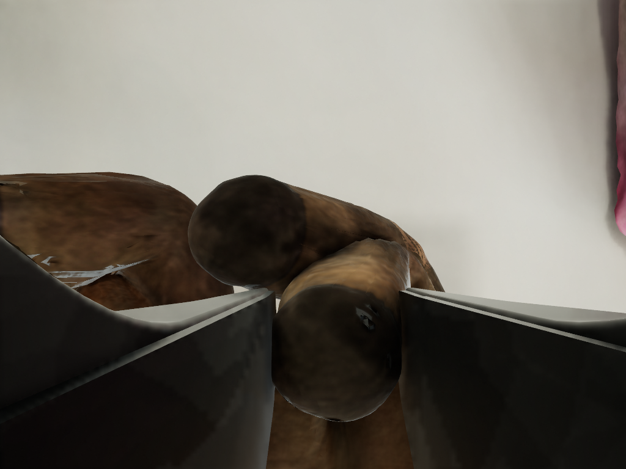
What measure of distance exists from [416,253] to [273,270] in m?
0.042

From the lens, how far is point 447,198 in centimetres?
27.7

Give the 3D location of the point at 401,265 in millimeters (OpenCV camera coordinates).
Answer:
(16, 6, 118)

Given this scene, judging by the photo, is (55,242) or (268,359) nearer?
(268,359)

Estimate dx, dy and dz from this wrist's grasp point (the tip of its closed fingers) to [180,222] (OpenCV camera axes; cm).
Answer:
(-3.2, -1.6, 3.6)

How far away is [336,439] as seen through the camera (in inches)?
4.92

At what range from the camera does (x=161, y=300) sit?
0.148m

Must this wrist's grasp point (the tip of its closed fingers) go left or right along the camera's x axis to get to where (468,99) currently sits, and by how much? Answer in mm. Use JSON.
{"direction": "right", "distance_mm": 65}

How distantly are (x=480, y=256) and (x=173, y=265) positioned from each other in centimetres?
16.4

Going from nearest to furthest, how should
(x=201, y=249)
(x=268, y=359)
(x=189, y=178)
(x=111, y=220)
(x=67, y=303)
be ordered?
(x=67, y=303) → (x=268, y=359) → (x=201, y=249) → (x=111, y=220) → (x=189, y=178)

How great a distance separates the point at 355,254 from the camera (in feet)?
0.379

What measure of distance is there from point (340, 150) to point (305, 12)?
0.214 ft

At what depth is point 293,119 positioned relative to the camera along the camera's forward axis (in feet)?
0.923

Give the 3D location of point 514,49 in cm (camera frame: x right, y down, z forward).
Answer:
(8.9, -8.2, 28.8)

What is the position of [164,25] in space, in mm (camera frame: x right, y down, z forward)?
(-65, -92, 288)

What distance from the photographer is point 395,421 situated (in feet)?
0.390

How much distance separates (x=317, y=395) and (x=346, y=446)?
0.037m

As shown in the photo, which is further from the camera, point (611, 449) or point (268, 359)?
point (268, 359)

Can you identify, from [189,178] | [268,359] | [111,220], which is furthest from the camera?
[189,178]

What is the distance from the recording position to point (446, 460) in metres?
0.074

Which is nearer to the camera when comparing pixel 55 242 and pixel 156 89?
pixel 55 242

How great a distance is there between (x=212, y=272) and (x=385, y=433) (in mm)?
43

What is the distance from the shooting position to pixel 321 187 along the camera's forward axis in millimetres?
277

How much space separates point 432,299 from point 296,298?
0.080ft

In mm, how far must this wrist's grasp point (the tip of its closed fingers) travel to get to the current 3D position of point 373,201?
171

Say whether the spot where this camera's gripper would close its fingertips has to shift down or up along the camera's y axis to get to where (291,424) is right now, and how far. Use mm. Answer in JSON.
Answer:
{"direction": "down", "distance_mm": 24}

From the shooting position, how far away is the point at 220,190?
0.112m
